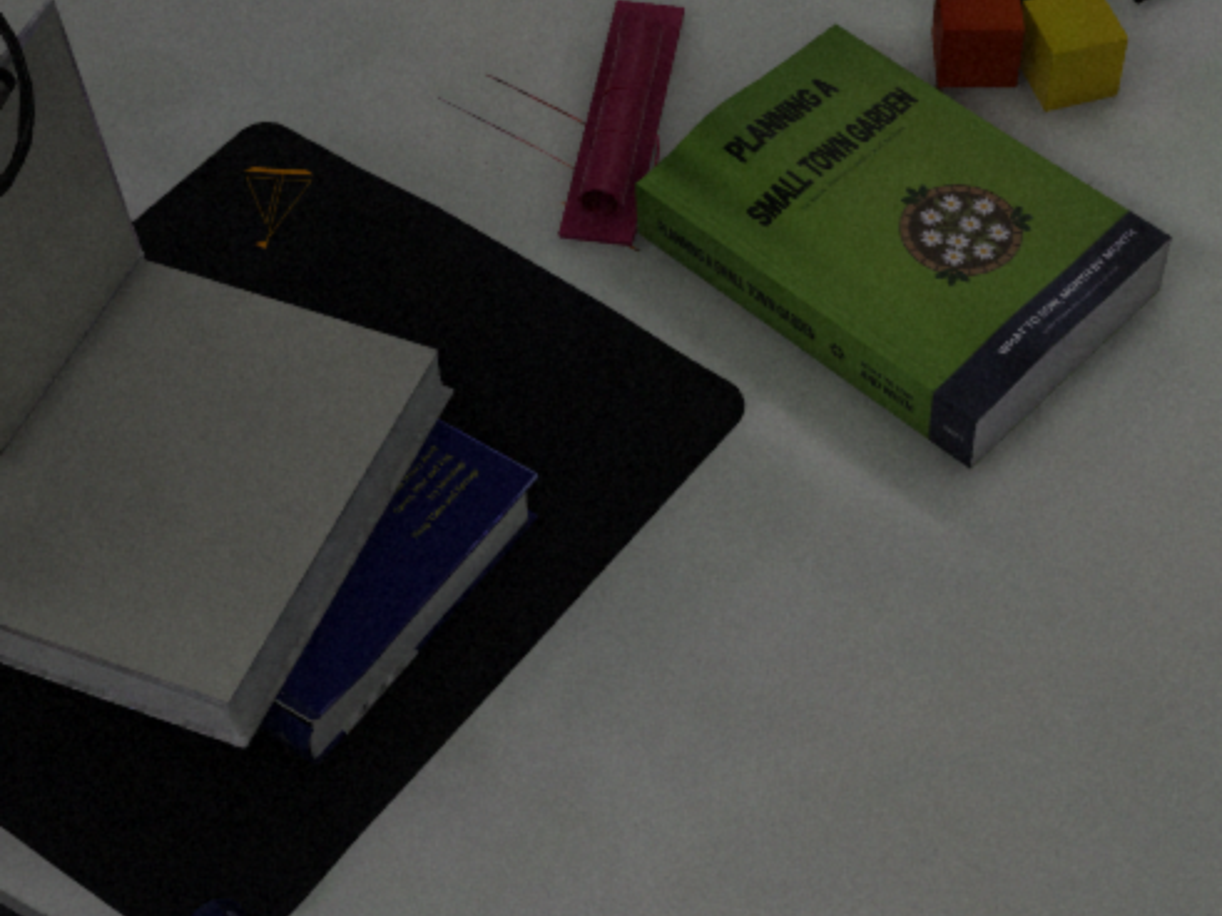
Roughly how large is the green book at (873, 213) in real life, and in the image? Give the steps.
True size ≈ 26.2 cm
Edge pixels: (720, 104), (1084, 363)
Size in the image = sqrt((1084 - 720)^2 + (363 - 104)^2) = 447 px
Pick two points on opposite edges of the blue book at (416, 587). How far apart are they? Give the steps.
True size ≈ 18.9 cm
Edge pixels: (313, 763), (497, 451)
Size in the image = sqrt((497 - 313)^2 + (763 - 451)^2) = 362 px
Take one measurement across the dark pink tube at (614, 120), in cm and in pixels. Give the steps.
True size ≈ 4.4 cm
Edge pixels: (587, 114), (656, 131)
Size in the image = sqrt((656 - 587)^2 + (131 - 114)^2) = 71 px
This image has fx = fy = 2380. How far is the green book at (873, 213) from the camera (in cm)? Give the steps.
Distance = focal length * true size / size in the image = 2380 * 26.2 / 447 = 139.5 cm
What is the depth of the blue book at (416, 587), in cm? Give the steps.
Distance = focal length * true size / size in the image = 2380 * 18.9 / 362 = 124.3 cm
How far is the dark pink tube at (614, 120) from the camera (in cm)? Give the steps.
Distance = focal length * true size / size in the image = 2380 * 4.4 / 71 = 147.5 cm
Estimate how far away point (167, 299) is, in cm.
126.8
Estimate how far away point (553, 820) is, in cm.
117.9
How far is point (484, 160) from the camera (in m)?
1.437
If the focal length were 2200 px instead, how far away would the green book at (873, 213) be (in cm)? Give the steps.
Distance = focal length * true size / size in the image = 2200 * 26.2 / 447 = 128.9 cm
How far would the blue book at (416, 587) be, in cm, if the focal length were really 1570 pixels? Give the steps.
Distance = focal length * true size / size in the image = 1570 * 18.9 / 362 = 82.0 cm
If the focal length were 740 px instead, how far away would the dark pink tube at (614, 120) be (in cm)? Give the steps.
Distance = focal length * true size / size in the image = 740 * 4.4 / 71 = 45.9 cm
